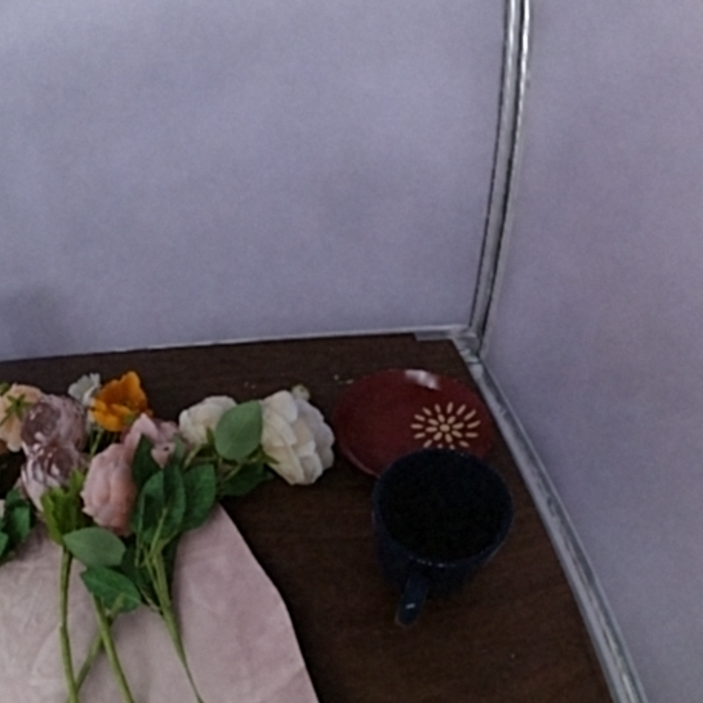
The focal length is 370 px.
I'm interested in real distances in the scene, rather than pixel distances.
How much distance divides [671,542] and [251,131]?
1.846 feet

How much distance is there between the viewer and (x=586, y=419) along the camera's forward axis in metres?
0.300

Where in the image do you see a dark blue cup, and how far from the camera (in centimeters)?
[426, 528], 27.3 centimeters

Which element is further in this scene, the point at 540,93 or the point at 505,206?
the point at 505,206

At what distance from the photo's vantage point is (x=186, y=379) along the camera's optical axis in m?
0.446

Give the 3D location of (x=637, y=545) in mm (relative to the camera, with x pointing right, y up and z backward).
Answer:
(233, -162, -212)

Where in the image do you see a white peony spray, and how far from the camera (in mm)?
(226, 462), 310 mm

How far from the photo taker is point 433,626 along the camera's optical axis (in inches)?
8.26

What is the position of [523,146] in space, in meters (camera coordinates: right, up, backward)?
(0.202, 0.247, -0.365)

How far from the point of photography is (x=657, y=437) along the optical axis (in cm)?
20.6

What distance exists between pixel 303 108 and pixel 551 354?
0.390 m

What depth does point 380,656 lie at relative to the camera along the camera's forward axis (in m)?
0.194

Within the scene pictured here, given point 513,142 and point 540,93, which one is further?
point 513,142

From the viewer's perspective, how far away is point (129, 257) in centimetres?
43.8

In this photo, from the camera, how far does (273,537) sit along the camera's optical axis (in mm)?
276

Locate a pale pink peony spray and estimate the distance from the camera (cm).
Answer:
(53, 459), 27.4 cm

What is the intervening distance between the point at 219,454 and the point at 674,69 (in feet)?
1.542

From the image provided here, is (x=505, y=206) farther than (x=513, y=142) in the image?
Yes

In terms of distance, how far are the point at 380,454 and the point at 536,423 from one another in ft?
0.658

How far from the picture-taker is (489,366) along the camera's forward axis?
0.534 meters
